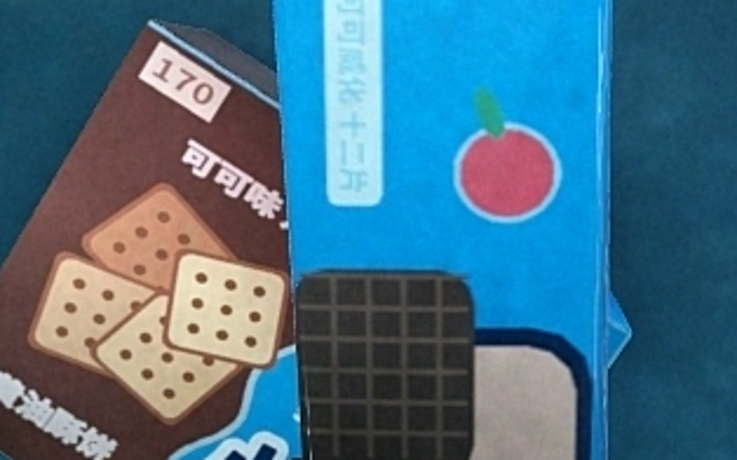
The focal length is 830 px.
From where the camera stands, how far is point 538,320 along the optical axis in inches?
5.12

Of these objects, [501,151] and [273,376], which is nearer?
[501,151]

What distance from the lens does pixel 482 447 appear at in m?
0.14

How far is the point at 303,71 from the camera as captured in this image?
0.13 metres

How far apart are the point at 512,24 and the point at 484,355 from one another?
0.05 meters

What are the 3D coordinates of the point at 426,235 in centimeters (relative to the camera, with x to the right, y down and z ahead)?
(0.9, 0.1, 13.0)

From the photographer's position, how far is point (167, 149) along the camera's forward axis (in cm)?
24.4

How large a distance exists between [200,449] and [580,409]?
155 millimetres

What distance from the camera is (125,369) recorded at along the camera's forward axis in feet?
0.85

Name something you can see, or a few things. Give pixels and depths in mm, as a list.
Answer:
- blue cookie box [451, 261]: 130 mm

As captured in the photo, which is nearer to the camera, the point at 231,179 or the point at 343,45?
the point at 343,45

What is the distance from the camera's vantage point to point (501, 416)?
134mm

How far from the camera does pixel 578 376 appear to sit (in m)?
0.13

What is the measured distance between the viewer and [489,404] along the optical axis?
0.13 metres

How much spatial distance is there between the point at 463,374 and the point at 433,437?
0.01 meters

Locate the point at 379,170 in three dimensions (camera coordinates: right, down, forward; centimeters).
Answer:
(0.2, -0.9, 12.9)
